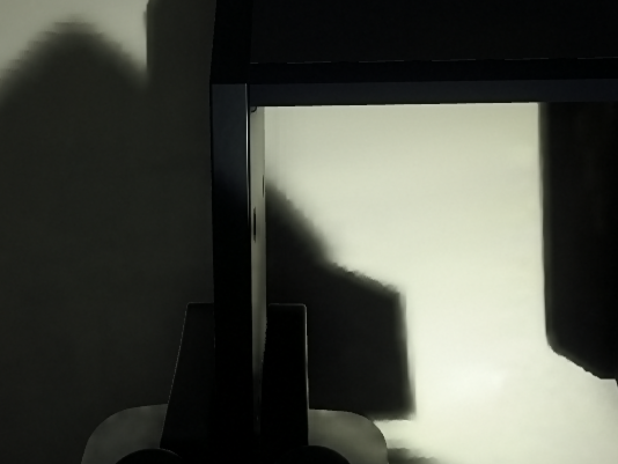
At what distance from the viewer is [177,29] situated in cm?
17.2

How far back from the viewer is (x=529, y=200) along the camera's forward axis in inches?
6.93

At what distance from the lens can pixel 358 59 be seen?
10.8 centimetres

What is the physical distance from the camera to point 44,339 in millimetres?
176

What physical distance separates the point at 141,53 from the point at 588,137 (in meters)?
0.102

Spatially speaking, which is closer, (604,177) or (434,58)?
(434,58)

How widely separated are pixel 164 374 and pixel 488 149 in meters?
0.090

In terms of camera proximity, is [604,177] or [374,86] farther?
[604,177]

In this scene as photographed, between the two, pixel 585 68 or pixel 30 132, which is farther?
pixel 30 132

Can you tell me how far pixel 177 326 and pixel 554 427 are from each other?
0.090m

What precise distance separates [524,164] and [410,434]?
2.63 inches

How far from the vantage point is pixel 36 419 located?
0.581 feet

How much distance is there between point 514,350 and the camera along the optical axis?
7.02 inches

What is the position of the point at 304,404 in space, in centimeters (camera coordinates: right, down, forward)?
(-0.1, 2.7, 12.0)

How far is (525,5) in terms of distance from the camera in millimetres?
115

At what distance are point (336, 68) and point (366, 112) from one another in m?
0.067

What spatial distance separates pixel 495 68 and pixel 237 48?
1.42 inches

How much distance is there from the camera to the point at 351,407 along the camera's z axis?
178mm

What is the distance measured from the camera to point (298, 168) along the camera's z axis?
0.174 meters

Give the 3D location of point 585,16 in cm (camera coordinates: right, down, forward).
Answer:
(4.0, -3.1, 11.3)

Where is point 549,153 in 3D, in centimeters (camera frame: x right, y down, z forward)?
(5.4, -1.8, 17.5)
